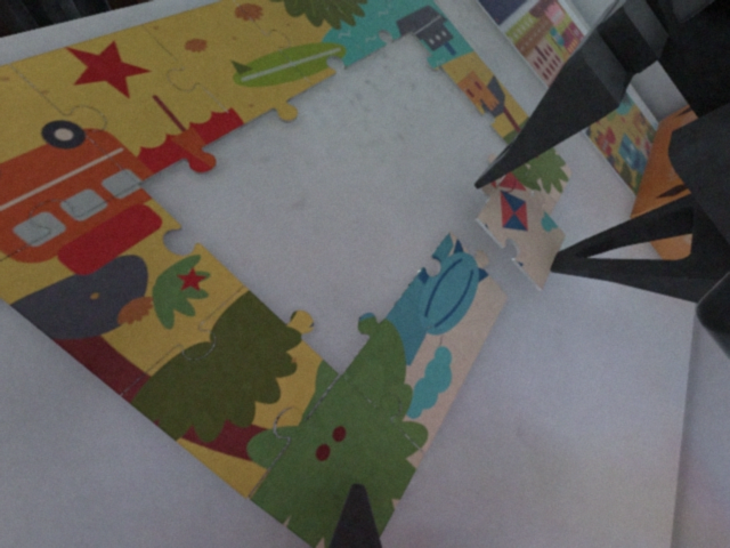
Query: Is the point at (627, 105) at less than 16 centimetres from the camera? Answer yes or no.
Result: No
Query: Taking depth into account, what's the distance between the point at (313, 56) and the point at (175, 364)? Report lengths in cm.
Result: 17.4
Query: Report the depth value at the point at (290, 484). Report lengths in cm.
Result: 10.3
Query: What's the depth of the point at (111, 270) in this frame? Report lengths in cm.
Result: 9.7
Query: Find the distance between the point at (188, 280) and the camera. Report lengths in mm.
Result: 105
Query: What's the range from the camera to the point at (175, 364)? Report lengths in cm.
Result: 9.8
